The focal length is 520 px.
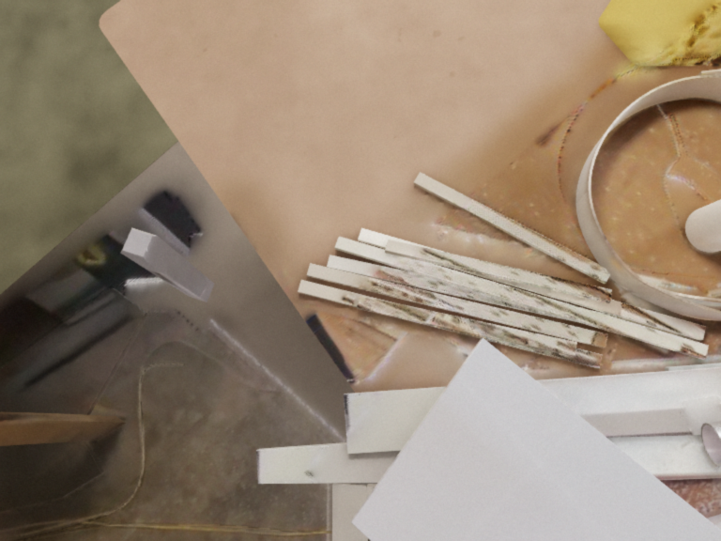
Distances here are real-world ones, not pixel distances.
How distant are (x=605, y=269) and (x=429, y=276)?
0.608 ft

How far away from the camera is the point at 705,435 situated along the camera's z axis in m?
0.484

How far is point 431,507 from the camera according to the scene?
450mm

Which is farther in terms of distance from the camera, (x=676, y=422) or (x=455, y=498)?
(x=676, y=422)

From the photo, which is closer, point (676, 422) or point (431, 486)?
point (431, 486)

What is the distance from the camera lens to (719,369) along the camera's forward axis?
50.2 centimetres

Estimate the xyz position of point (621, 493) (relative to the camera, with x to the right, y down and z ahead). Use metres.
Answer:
(0.223, 0.191, 0.442)

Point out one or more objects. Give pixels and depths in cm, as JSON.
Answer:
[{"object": "trim strip", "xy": [341, 266], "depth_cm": 57.9}, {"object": "off-white circular band", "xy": [674, 301], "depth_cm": 50.7}]

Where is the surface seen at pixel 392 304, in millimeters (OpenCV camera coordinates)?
(35, 37, 558)

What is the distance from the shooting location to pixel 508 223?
1.863ft

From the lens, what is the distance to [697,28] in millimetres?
574

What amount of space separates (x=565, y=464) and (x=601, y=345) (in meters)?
0.141

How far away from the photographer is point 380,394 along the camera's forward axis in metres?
0.531

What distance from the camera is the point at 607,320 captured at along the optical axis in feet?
1.736

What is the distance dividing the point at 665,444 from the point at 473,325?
21.3cm

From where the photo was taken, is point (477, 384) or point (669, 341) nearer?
point (477, 384)

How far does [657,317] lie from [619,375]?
0.252 feet

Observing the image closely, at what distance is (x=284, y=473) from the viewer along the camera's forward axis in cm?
53.7
